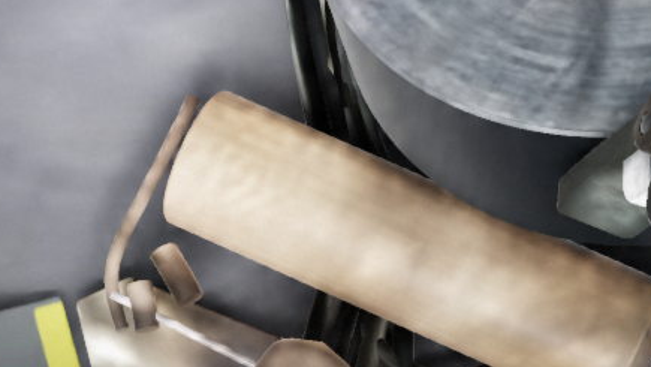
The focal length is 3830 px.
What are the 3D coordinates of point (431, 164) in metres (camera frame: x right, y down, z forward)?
(0.024, -0.004, 0.865)

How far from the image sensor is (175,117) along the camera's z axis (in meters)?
0.919

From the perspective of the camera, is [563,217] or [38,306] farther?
[38,306]

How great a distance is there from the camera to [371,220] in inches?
34.22

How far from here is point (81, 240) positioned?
915 millimetres

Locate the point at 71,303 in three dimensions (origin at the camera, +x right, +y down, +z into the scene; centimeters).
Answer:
(-6.1, 2.8, 91.2)

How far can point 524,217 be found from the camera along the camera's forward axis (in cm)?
85.7

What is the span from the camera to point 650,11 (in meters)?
0.828

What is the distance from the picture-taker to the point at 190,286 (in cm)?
88.5

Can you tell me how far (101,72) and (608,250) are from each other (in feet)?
0.427

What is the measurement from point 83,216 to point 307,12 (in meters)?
0.072

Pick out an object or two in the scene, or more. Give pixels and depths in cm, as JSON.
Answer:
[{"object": "wooden handle", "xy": [452, 262], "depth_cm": 86.5}]

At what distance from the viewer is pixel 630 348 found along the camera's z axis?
33.67 inches

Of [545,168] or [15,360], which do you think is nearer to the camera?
[545,168]

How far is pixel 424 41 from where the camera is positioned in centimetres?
83.6

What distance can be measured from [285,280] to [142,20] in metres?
0.073

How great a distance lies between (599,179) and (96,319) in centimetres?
15.4
